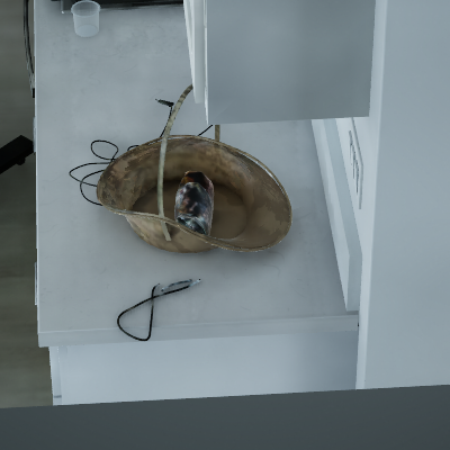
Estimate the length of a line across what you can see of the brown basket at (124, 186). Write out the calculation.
Real size ≈ 30.0 cm
Opposite edges: (152, 245), (246, 152)
Apparent size = √((246 - 152)² + (245 - 152)²) = 132 px
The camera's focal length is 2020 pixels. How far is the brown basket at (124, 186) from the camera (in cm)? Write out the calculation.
Distance from the camera = focal length × real size / apparent size = 2020 × 30.0 / 132 = 459.1 cm
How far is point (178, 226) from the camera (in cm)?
421.1
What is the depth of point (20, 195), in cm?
594.1
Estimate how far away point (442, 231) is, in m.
3.869
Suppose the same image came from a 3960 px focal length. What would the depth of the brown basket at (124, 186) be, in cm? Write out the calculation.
Distance from the camera = focal length × real size / apparent size = 3960 × 30.0 / 132 = 900.0 cm
